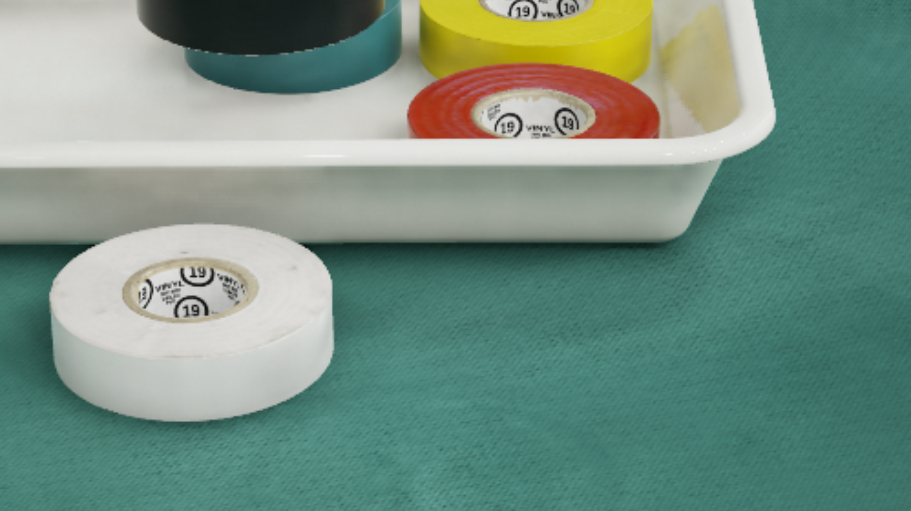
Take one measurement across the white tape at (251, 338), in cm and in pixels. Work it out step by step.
Real size ≈ 7.5 cm
Opposite edges: (51, 327), (331, 318)
Size in pixels = √((331 − 51)² + (327 − 318)²) = 280 px
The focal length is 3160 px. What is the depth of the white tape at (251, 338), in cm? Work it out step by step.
Distance from the camera = focal length × real size ÷ size in pixels = 3160 × 7.5 ÷ 280 = 84.6 cm
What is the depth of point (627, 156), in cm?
86.6
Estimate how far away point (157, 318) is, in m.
0.841
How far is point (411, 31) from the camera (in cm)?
104.2
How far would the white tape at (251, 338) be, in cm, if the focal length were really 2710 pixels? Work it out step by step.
Distance from the camera = focal length × real size ÷ size in pixels = 2710 × 7.5 ÷ 280 = 72.6 cm
